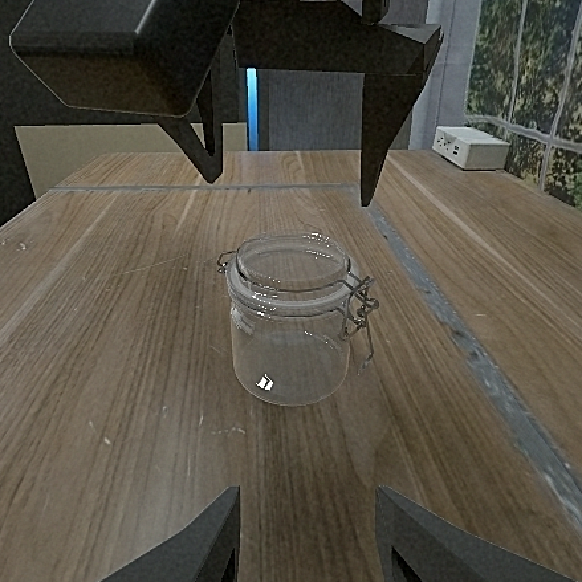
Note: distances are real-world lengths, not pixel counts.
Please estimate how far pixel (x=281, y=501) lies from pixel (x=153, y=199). 46 centimetres
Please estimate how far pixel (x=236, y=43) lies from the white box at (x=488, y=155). 65 centimetres
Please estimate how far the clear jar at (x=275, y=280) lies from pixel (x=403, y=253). 25 centimetres
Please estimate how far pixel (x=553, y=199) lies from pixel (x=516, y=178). 10 centimetres
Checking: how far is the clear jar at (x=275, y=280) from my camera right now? 21 centimetres
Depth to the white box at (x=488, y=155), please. 67 centimetres
